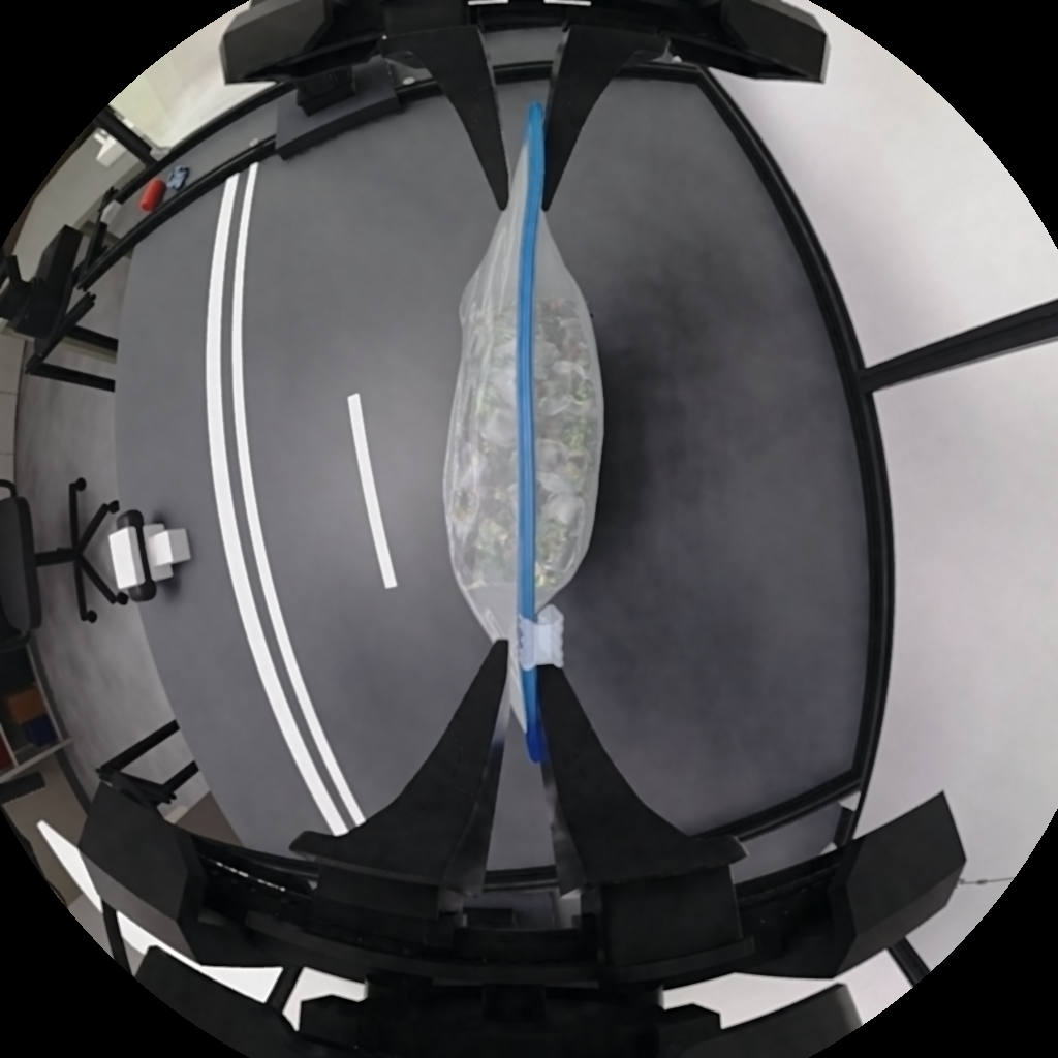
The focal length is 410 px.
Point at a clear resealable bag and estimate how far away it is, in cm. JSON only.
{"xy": [538, 344], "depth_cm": 11.3}
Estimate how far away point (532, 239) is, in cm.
8.6
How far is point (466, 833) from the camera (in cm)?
6.0
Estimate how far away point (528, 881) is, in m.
0.292
